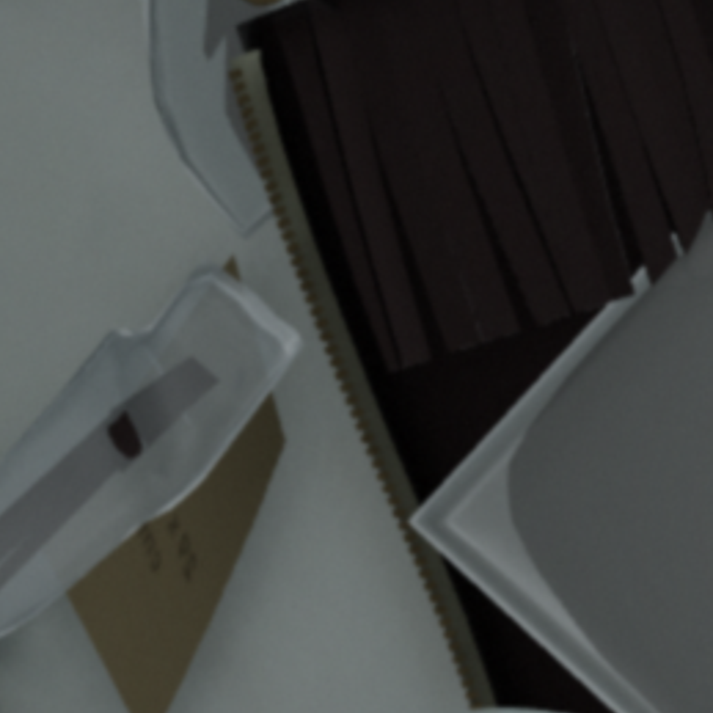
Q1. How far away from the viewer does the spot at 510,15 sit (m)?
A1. 0.223

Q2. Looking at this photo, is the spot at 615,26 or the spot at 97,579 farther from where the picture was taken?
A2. spot at 97,579

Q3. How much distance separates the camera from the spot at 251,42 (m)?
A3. 0.240

